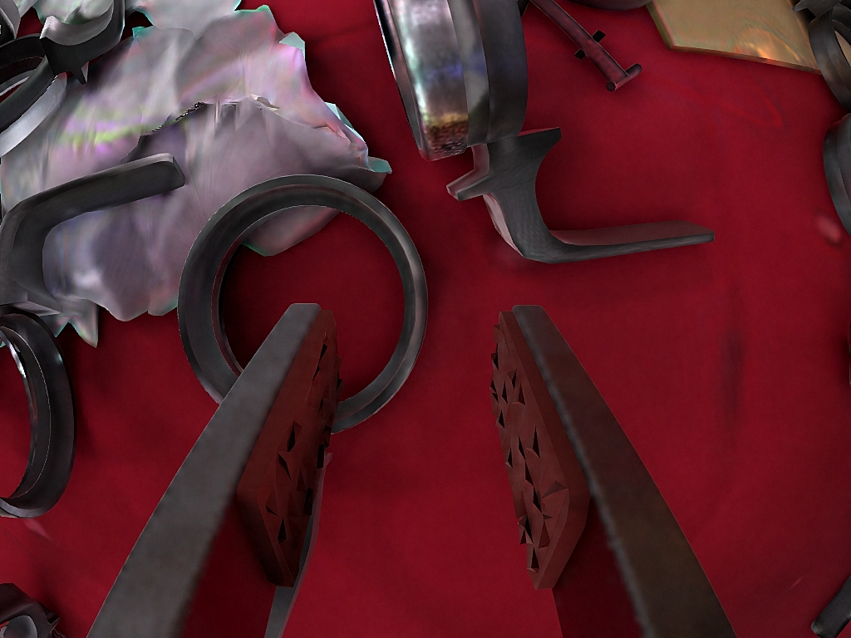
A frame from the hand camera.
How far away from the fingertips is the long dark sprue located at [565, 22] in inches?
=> 5.2 in
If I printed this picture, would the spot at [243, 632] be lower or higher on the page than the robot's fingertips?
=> lower
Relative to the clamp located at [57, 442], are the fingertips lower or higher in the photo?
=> higher
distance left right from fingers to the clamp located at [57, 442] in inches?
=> 5.6 in left
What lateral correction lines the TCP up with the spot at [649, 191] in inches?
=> 3.2 in right
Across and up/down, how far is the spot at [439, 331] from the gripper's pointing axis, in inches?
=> 0.3 in right, 1.0 in down
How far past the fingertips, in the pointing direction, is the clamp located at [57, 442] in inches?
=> 1.1 in
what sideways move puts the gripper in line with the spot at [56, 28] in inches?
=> 5.9 in left
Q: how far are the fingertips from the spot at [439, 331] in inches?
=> 2.4 in
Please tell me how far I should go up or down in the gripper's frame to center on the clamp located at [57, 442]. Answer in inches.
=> 2.4 in down
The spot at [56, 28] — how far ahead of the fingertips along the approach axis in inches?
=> 3.2 in
